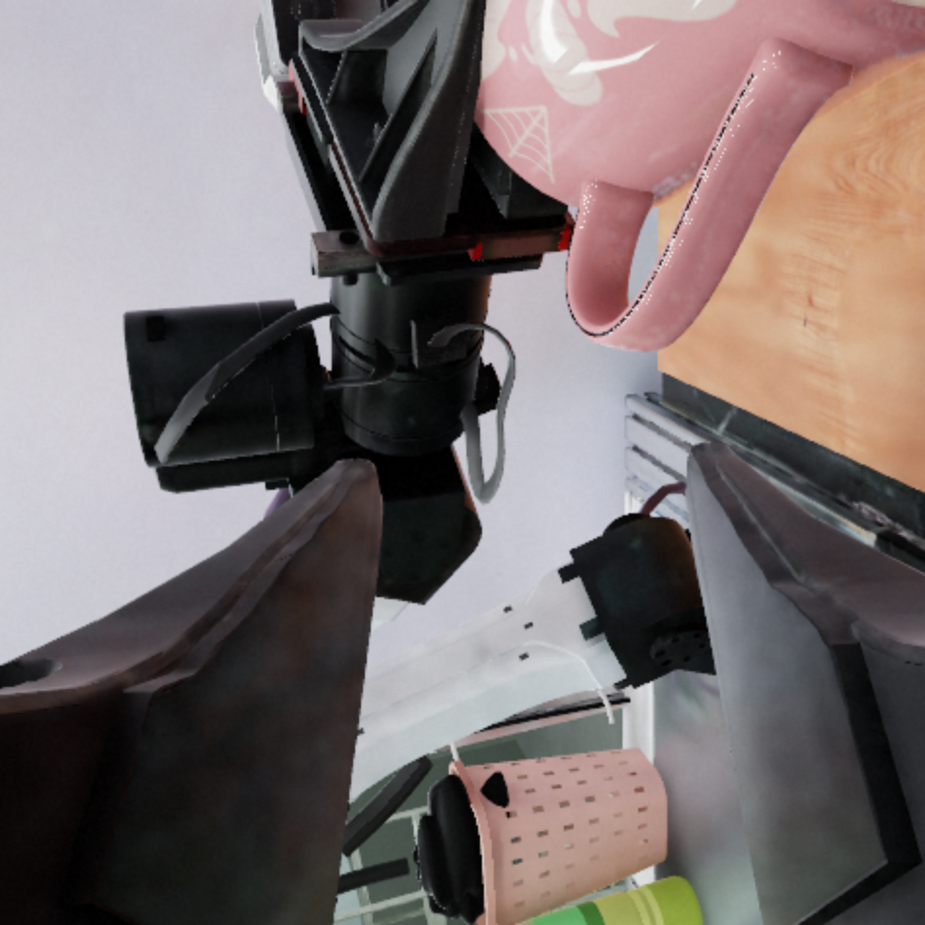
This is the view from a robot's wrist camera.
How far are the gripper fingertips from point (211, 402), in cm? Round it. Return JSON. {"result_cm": 23}
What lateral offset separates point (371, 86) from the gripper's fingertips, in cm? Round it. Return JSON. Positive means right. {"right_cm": -5}
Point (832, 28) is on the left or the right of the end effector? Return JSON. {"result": "right"}
